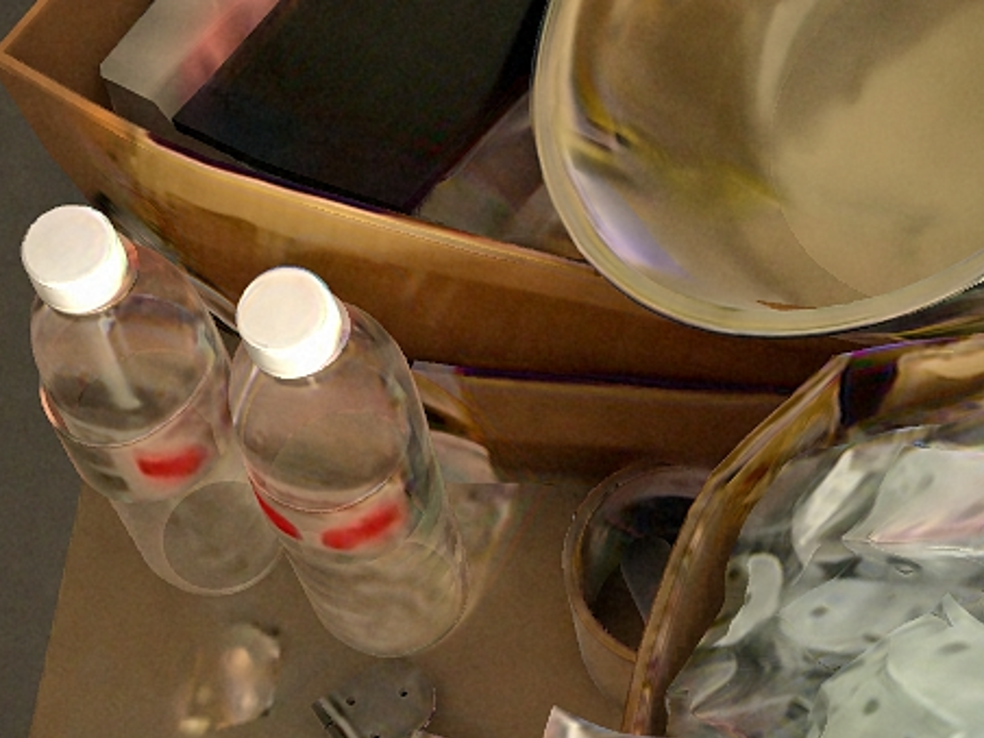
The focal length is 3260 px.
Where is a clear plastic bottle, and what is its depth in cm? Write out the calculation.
Location: (403, 551)
Opposite edges: (261, 507), (437, 454)
Apparent size = sqrt((437 - 261)^2 + (507 - 454)^2) = 184 px
Real size ≈ 6.3 cm
Depth = focal length * real size / apparent size = 3260 * 6.3 / 184 = 111.6 cm
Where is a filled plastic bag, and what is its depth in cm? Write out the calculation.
Location: (941, 525)
Opposite edges: (866, 513), (972, 594)
Apparent size = sqrt((972 - 866)^2 + (594 - 513)^2) = 133 px
Real size ≈ 4.1 cm
Depth = focal length * real size / apparent size = 3260 * 4.1 / 133 = 100.5 cm
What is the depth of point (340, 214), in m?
1.051
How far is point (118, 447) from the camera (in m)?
1.112
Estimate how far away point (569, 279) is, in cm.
105.6
